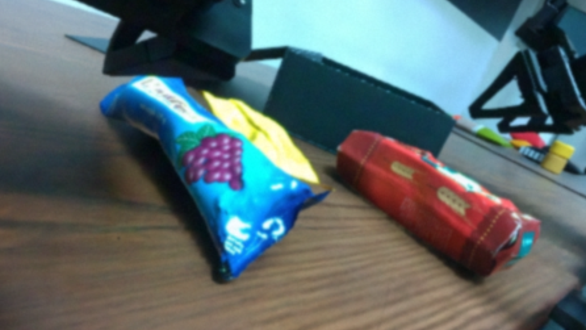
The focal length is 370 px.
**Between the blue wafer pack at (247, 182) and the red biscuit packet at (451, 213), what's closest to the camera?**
The blue wafer pack

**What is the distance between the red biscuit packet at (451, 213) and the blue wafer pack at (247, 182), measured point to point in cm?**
14.7 cm

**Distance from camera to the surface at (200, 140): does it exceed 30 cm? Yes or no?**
No

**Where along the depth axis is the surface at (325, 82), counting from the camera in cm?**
36.8 cm

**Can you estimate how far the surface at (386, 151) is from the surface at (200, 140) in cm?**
15.1 cm

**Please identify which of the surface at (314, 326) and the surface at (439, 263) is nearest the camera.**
The surface at (314, 326)

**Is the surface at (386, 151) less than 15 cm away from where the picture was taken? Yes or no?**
No

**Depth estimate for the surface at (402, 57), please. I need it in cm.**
124.8 cm

